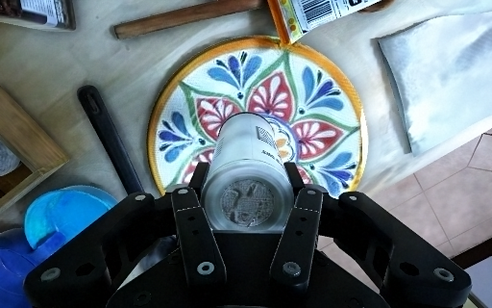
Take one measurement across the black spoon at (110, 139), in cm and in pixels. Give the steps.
True size ≈ 2.3 cm
Endpoints: (102, 144), (120, 135)
Size in pixels = √((120 - 102)² + (144 - 135)²) = 20 px
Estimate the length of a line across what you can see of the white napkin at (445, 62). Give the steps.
True size ≈ 13.9 cm
Endpoints: (432, 19), (465, 128)
Size in pixels = √((465 - 432)² + (128 - 19)²) = 114 px
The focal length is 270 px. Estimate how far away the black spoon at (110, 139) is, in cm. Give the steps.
Distance = focal length × true size / size in pixels = 270 × 2.3 / 20 = 31.1 cm
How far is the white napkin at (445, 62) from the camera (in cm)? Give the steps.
Distance = focal length × true size / size in pixels = 270 × 13.9 / 114 = 32.9 cm
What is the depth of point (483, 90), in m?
0.32
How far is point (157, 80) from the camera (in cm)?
31.1
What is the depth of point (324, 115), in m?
0.32
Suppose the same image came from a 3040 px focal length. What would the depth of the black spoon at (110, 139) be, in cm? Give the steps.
Distance = focal length × true size / size in pixels = 3040 × 2.3 / 20 = 349.6 cm
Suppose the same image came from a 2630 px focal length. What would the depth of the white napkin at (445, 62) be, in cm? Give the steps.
Distance = focal length × true size / size in pixels = 2630 × 13.9 / 114 = 320.7 cm
